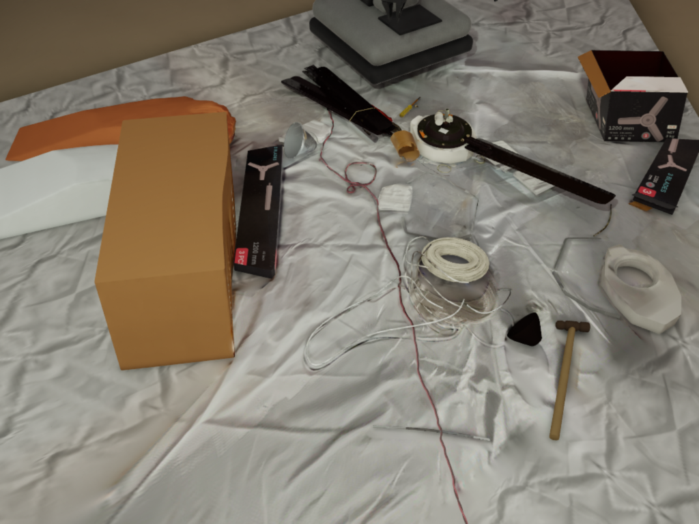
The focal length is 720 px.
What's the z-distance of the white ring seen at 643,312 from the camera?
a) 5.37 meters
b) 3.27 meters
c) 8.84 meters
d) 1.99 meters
d
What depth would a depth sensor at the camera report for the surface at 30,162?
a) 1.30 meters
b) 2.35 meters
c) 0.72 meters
b
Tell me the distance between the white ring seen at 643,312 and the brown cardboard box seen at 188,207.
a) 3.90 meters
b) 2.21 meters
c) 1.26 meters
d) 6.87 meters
c
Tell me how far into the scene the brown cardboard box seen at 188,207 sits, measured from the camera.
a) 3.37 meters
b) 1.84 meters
b
